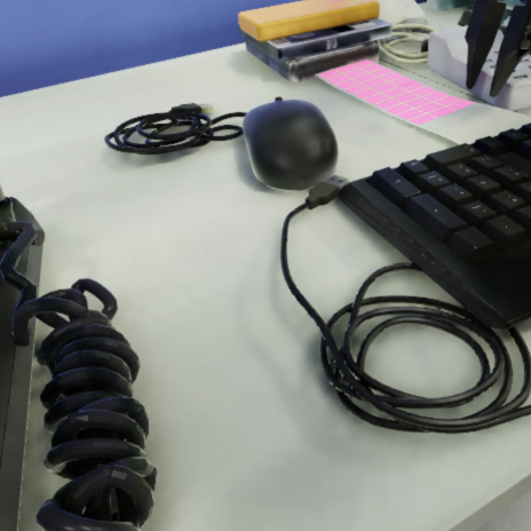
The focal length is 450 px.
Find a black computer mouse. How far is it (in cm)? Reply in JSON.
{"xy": [302, 160], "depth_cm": 29.2}
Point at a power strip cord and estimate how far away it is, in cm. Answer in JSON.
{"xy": [102, 450], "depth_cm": 14.3}
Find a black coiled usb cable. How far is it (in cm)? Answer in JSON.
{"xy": [193, 120], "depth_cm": 36.8}
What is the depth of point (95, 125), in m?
0.411
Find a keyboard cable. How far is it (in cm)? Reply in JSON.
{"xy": [389, 406], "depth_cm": 16.3}
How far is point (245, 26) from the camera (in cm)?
47.6
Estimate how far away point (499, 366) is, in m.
0.177
